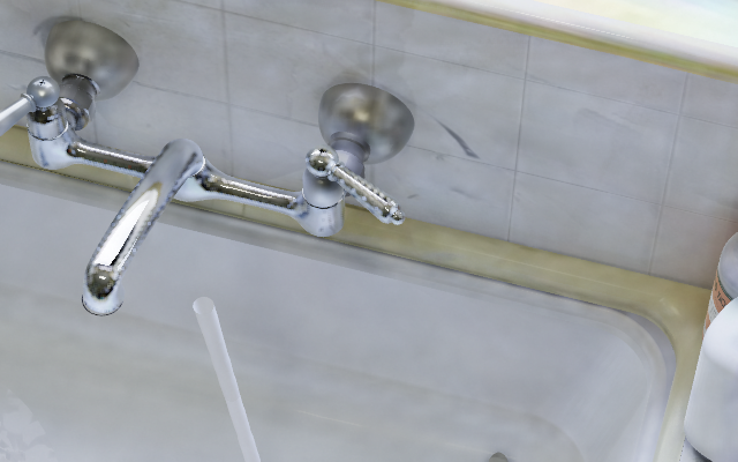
Let me know how far beyond the faucet spout at column 125, row 231 the surface at column 527, row 454 sits along the viewing direction. Tell me briefly.
Answer:
Roughly 1.0 ft farther from the camera.
How far into the scene is the tap handle at column 328, row 157, counting from the camera? Tell me briefly.
Answer:
Somewhere near 5.7 ft.
In this picture, how far from the camera is the surface at column 231, row 181? Answer in a sentence.
Answer:
The surface at column 231, row 181 sits about 5.9 ft away.
